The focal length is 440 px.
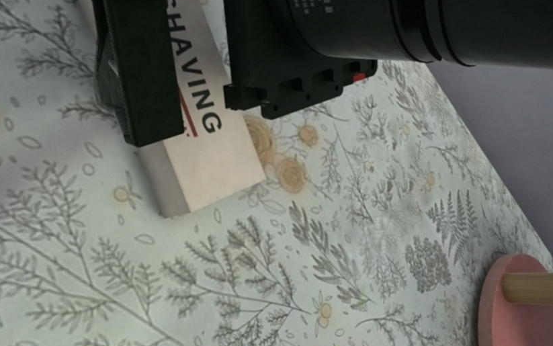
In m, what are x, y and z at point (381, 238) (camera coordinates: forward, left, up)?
(0.382, -0.091, -0.057)

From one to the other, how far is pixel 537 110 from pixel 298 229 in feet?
1.09

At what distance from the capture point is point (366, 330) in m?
0.35

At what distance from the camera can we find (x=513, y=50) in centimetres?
11.0

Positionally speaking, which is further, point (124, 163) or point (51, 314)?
point (124, 163)

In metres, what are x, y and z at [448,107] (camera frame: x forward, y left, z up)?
(0.494, -0.191, 0.072)

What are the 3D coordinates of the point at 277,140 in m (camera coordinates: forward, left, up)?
(0.327, -0.001, 0.024)

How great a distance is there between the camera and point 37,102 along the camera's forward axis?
0.23 meters

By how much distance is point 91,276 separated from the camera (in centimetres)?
22.8

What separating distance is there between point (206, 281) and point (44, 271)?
0.09 m

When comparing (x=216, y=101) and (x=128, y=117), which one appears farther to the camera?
(x=216, y=101)

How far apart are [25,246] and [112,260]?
4.4 centimetres

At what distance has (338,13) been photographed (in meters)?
0.13

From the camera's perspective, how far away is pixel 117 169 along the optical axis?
247mm

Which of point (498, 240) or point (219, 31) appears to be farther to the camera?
point (498, 240)

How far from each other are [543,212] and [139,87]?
0.59 meters

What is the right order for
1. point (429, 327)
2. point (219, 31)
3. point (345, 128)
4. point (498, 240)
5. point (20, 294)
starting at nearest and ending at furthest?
point (20, 294) < point (219, 31) < point (345, 128) < point (429, 327) < point (498, 240)

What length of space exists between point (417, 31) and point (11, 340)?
0.21 m

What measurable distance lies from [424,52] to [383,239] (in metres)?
0.28

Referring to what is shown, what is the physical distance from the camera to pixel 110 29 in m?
0.14

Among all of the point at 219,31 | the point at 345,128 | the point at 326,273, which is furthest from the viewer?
the point at 345,128

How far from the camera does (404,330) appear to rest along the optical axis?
379 millimetres

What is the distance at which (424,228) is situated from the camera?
0.42 meters
